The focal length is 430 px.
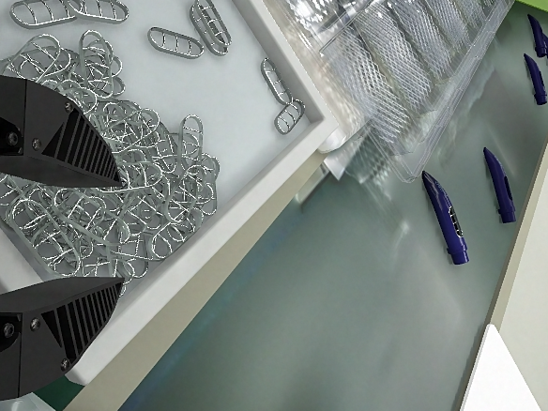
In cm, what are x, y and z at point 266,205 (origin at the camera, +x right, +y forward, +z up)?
(-0.8, 49.1, 0.0)

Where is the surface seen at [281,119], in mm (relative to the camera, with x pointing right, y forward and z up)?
(7, 456, 91)

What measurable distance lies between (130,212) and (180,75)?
0.482 feet

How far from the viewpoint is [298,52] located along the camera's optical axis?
539 millimetres

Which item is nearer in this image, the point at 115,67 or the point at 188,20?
the point at 115,67

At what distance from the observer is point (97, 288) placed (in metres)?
0.155

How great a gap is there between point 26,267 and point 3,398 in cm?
16.9

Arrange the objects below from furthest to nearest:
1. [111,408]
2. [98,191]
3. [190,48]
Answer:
1. [190,48]
2. [111,408]
3. [98,191]

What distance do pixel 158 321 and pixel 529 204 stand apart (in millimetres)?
907

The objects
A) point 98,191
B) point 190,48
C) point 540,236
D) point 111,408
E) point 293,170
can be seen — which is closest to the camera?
point 98,191

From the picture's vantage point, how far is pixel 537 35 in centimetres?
132.9

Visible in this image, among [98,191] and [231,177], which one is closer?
[98,191]

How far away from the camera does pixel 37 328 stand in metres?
0.121

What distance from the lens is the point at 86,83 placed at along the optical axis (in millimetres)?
305

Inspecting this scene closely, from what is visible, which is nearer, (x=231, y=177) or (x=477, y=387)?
(x=231, y=177)

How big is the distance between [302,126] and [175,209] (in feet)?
0.623

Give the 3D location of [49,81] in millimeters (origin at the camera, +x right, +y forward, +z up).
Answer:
(-155, 291, 86)

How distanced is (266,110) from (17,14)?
0.230 m

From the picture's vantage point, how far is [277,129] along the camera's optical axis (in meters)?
0.445

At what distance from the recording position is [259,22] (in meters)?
0.447

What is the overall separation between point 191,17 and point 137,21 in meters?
0.057

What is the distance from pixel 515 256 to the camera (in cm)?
87.0

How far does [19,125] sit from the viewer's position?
0.384 ft
